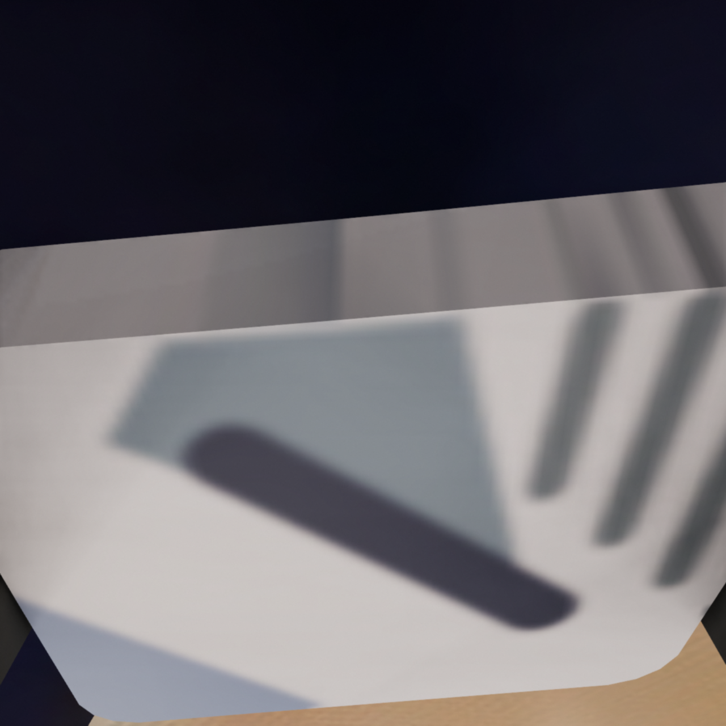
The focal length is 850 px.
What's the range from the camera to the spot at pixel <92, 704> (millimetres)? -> 101
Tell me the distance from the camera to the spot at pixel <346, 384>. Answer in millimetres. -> 64
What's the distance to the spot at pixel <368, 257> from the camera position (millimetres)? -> 64
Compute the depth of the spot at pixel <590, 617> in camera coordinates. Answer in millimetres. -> 87
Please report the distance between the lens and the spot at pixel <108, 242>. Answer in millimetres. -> 69
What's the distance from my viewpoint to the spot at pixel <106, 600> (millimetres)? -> 85
